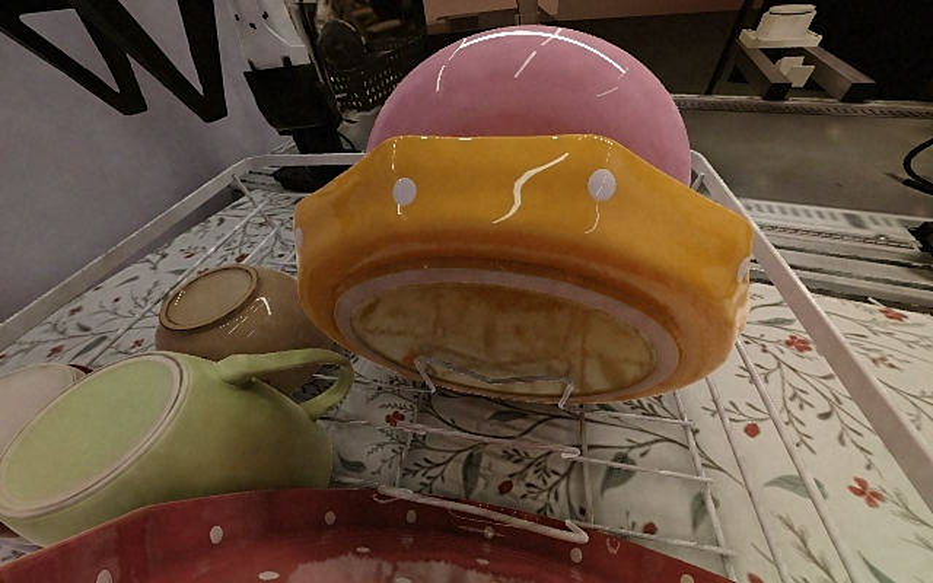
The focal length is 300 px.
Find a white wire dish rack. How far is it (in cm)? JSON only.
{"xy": [822, 335], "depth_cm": 12.2}
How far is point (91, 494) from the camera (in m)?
0.09
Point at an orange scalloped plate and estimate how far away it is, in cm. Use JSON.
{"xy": [629, 302], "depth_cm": 8.5}
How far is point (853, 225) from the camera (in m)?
0.32
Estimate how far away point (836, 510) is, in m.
0.17
